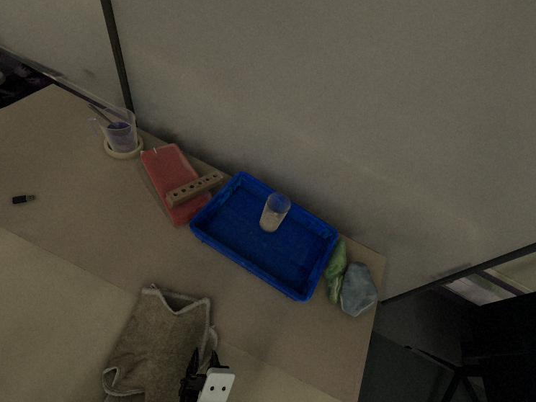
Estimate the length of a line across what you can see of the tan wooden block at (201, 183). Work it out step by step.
Real span ≈ 15.5 cm
Edges: (168, 200), (221, 174)
Span in the image = √((221 − 168)² + (200 − 174)²) = 59 px
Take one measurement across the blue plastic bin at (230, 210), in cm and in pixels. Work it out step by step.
Real span ≈ 36.3 cm
Edges: (211, 198), (322, 270)
Span in the image = √((322 − 211)² + (270 − 198)²) = 132 px
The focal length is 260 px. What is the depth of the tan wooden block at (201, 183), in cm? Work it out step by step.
Distance from the camera = focal length × real span ÷ span in the image = 260 × 15.5 ÷ 59 = 68.3 cm
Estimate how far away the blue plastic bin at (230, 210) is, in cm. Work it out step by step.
Distance from the camera = focal length × real span ÷ span in the image = 260 × 36.3 ÷ 132 = 71.5 cm
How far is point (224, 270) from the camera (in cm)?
68.5
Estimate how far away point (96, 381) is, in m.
0.497
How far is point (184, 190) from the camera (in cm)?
71.0
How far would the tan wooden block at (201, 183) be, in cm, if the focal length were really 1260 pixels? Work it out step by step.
Distance from the camera = focal length × real span ÷ span in the image = 1260 × 15.5 ÷ 59 = 331.0 cm
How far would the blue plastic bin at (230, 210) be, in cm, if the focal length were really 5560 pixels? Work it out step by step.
Distance from the camera = focal length × real span ÷ span in the image = 5560 × 36.3 ÷ 132 = 1529.0 cm
